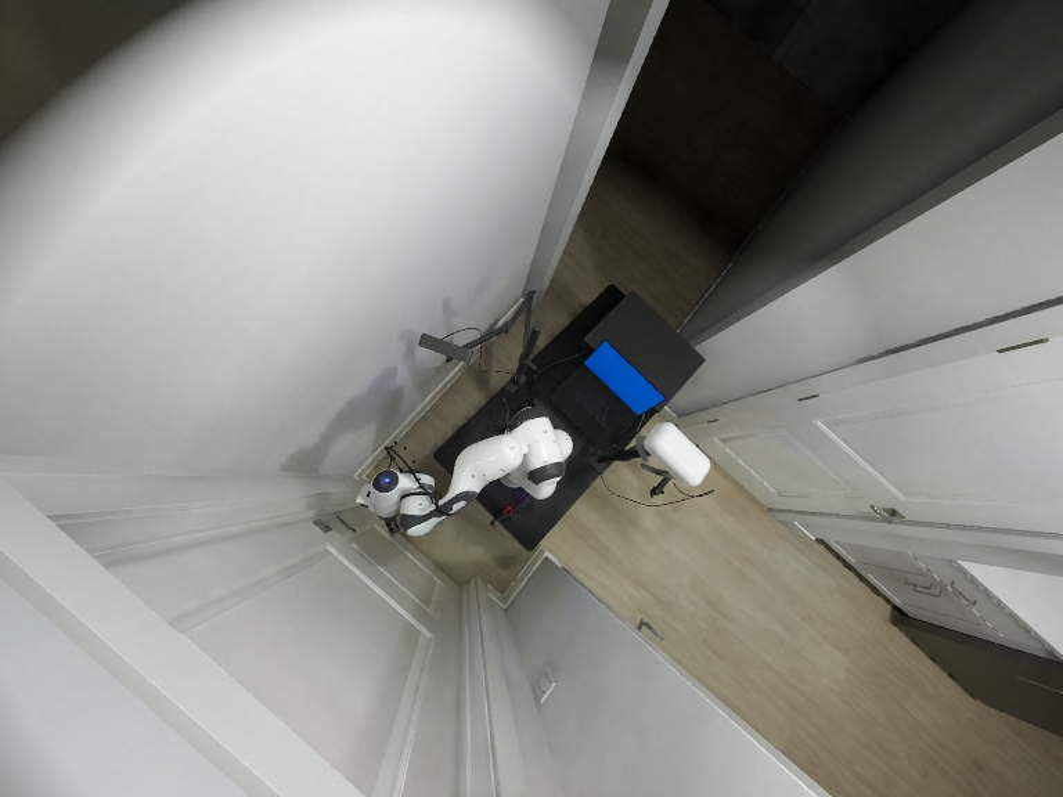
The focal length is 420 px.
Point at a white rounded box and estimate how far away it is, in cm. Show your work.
Position in the image: (663, 443)
Edges: (643, 433), (699, 484)
Span in pixels = √((699 - 643)² + (484 - 433)²) = 76 px
Real span ≈ 20.7 cm
Depth = focal length × real span / span in pixels = 420 × 20.7 / 76 = 114.4 cm
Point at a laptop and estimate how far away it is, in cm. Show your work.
Position in the image: (594, 410)
Edges: (577, 428), (636, 368)
Span in pixels = √((636 - 577)² + (428 - 368)²) = 84 px
Real span ≈ 37.5 cm
Depth = focal length × real span / span in pixels = 420 × 37.5 / 84 = 187.5 cm
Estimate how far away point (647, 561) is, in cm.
265.8
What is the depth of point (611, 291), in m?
2.084
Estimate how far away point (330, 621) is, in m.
1.050
